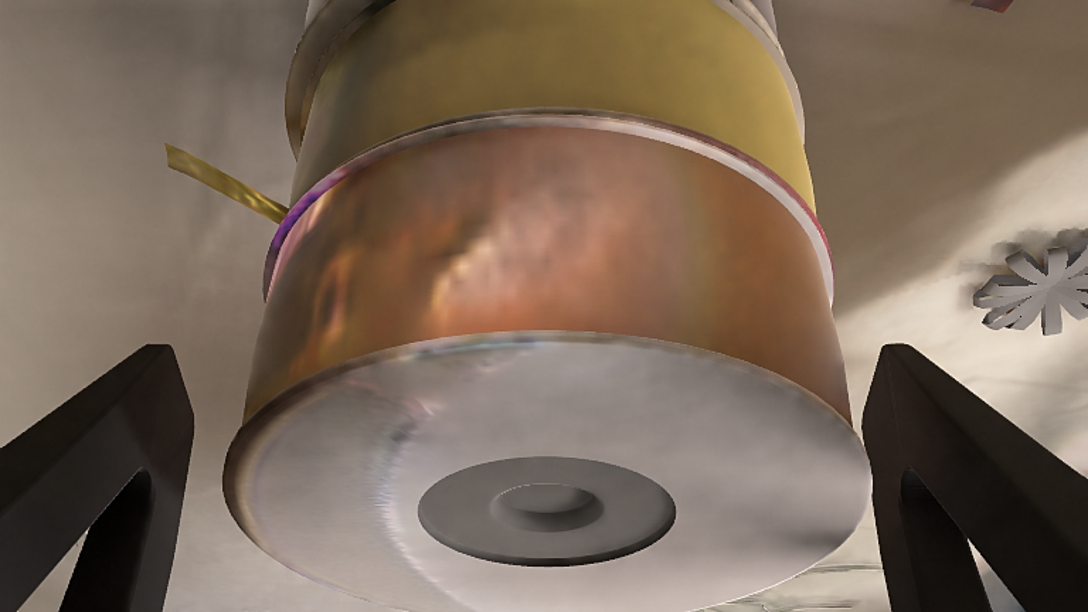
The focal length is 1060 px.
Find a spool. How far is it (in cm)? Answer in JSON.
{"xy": [631, 438], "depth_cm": 10.1}
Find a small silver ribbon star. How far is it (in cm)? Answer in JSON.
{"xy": [1068, 289], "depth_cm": 21.2}
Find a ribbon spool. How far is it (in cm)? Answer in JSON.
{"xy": [316, 29], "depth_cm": 13.0}
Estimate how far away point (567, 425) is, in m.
0.099
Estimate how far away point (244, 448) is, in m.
0.103
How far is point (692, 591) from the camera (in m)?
0.133
